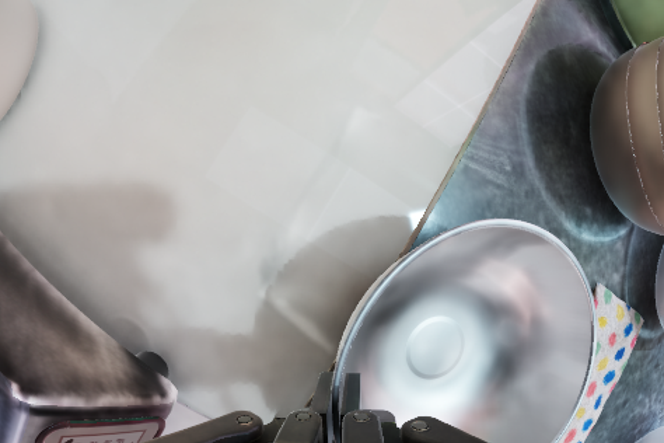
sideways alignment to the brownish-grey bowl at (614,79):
right by 7 inches
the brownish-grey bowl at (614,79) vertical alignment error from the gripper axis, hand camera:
up by 7 inches
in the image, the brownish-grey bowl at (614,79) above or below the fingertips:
above
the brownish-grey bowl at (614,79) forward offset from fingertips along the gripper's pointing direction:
2 inches
